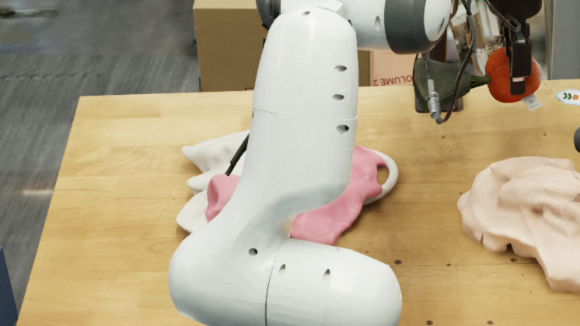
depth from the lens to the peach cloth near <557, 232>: 2.0 m
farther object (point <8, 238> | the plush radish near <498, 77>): Point <8, 238>
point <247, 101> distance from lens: 2.5 m
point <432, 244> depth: 2.1 m
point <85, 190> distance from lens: 2.3 m
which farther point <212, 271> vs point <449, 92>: Point <449, 92>
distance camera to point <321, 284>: 1.6 m
